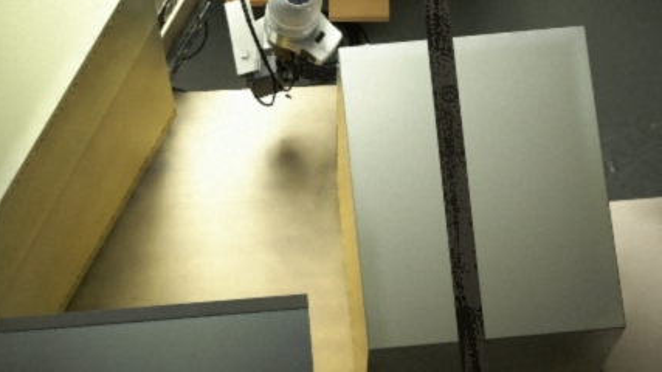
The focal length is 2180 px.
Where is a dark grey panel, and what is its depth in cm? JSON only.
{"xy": [160, 313], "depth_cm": 265.2}
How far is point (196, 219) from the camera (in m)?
3.950
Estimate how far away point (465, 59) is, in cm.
330.5
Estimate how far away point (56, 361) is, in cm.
263.9
